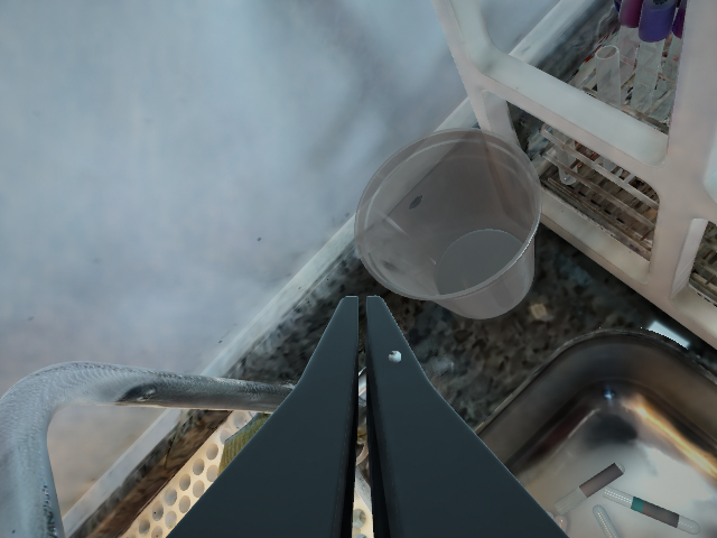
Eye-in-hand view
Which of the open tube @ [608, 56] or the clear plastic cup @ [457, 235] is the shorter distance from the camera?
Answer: Pretty sure it's the open tube.
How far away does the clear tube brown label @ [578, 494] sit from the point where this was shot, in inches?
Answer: Its depth is about 18.5 inches.
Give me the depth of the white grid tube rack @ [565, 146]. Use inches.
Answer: About 11.9 inches.
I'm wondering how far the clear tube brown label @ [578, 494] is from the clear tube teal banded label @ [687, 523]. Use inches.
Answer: I get 3.5 inches.
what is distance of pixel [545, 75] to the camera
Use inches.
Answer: Estimated at 9.2 inches.
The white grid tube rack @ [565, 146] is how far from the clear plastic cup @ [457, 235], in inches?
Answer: Straight line: 5.0 inches.
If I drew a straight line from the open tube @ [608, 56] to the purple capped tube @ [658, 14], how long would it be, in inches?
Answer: Somewhere around 1.2 inches.
